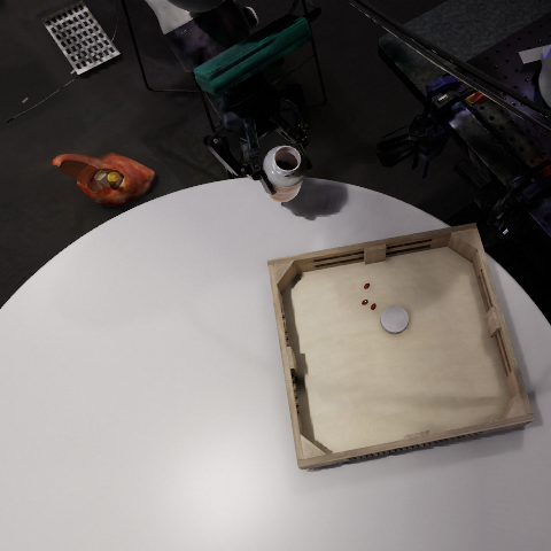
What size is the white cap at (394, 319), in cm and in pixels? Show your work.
Actual size ≈ 4.1 cm
Edge pixels: (394, 305), (394, 334)
Size in pixels = 334 − 305 = 29 px
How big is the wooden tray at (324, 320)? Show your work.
Actual size ≈ 29.8 cm
Edge pixels: (282, 365), (504, 320)
Size in pixels = √((504 − 282)² + (365 − 320)²) = 227 px
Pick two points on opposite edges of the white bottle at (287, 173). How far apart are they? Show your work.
Actual size ≈ 4.9 cm
Edge pixels: (266, 173), (305, 174)
Size in pixels = √((305 − 266)² + (174 − 173)²) = 39 px
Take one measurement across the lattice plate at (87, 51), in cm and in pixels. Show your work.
Actual size ≈ 18.3 cm
Edge pixels: (61, 50), (98, 24)
Size in pixels = √((98 − 61)² + (50 − 24)²) = 45 px
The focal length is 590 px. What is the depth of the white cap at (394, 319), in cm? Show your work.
Distance = focal length × actual size / size in pixels = 590 × 4.1 / 29 = 83.4 cm
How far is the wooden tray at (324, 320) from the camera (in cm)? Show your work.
Distance = focal length × actual size / size in pixels = 590 × 29.8 / 227 = 77.5 cm
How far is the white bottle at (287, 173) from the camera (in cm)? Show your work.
Distance = focal length × actual size / size in pixels = 590 × 4.9 / 39 = 74.1 cm
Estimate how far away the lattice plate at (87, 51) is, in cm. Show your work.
Distance = focal length × actual size / size in pixels = 590 × 18.3 / 45 = 239.9 cm
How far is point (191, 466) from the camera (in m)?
0.772
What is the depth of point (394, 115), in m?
2.247
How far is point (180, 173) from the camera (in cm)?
214.8
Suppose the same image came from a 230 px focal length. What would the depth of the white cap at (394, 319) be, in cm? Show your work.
Distance = focal length × actual size / size in pixels = 230 × 4.1 / 29 = 32.5 cm
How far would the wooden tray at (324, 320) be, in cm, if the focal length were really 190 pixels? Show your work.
Distance = focal length × actual size / size in pixels = 190 × 29.8 / 227 = 24.9 cm
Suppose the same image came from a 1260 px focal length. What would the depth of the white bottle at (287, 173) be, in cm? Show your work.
Distance = focal length × actual size / size in pixels = 1260 × 4.9 / 39 = 158.3 cm
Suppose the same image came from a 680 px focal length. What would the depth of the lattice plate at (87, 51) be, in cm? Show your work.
Distance = focal length × actual size / size in pixels = 680 × 18.3 / 45 = 276.5 cm
